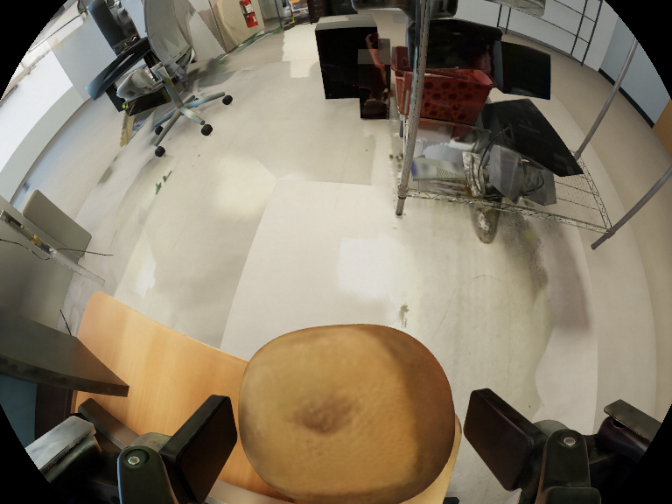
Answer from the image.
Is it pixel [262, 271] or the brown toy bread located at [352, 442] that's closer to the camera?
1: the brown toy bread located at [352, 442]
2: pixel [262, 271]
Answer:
1
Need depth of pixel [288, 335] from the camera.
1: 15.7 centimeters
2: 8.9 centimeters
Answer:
2
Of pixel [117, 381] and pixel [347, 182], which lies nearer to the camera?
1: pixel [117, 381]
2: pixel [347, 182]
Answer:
1
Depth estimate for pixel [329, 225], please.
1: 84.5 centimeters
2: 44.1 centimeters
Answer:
1
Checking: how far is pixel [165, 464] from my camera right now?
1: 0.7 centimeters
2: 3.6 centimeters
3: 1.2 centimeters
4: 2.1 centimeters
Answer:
2
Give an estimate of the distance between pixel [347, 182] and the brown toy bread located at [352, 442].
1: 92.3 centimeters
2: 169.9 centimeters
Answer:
1
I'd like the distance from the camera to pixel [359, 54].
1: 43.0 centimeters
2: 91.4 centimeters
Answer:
2
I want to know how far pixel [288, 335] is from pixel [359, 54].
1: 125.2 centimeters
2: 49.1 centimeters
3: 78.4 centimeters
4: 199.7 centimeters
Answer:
1
